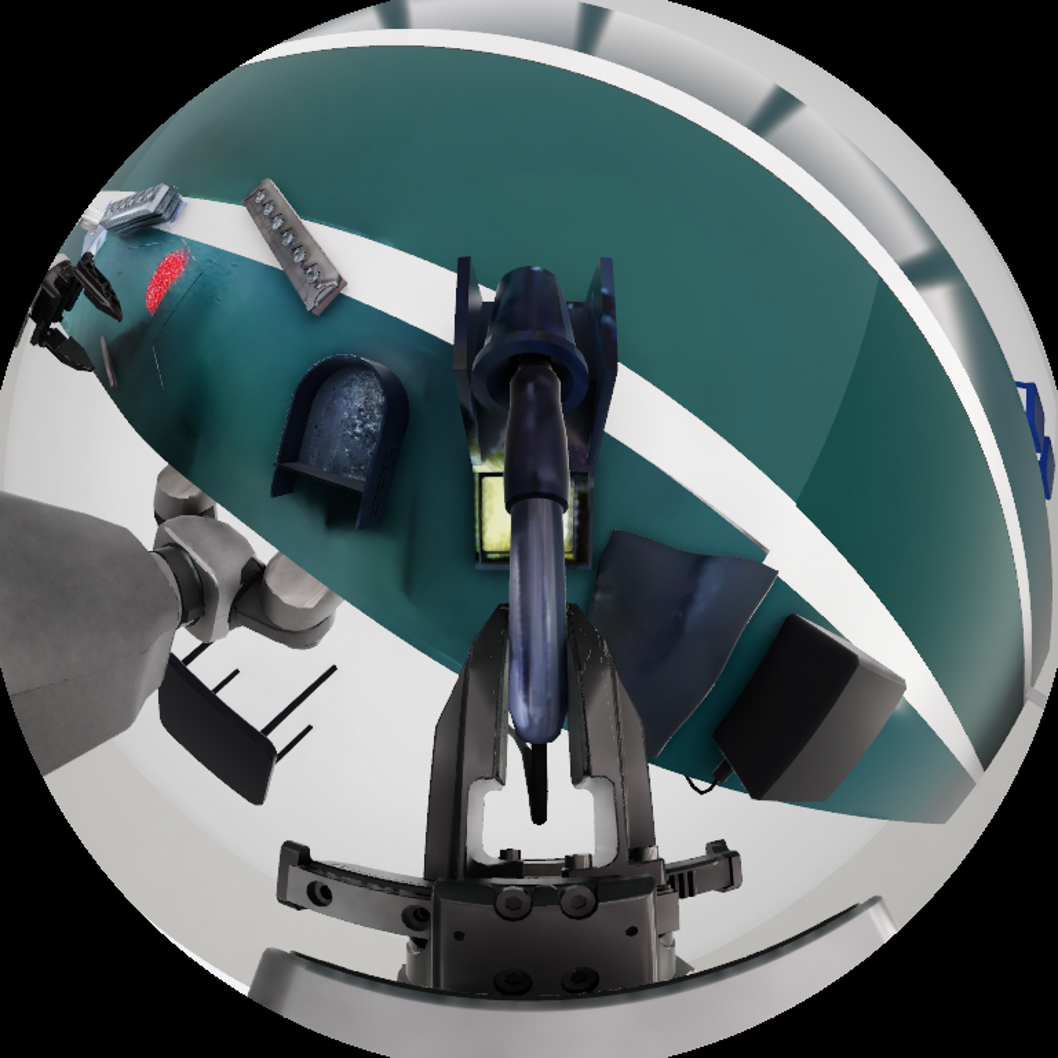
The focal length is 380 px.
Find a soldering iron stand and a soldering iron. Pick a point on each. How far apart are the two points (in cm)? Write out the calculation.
Soldering iron stand: at (504, 321), depth ≈ 13.1 cm
Soldering iron: at (535, 488), depth ≈ 10.8 cm
Offset across the image ≈ 7.0 cm
Depth offset = 13.1 - 10.8 = 2.3 cm
Total distance = √(offset across the image² + depth offset²) = √(7.0² + 2.3²) = 7.4 cm
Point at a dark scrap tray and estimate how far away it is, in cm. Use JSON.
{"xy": [345, 393], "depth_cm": 23.4}
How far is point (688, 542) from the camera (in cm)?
25.4
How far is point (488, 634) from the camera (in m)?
0.096
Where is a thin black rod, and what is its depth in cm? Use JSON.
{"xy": [540, 791], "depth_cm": 7.9}
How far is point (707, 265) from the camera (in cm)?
21.9
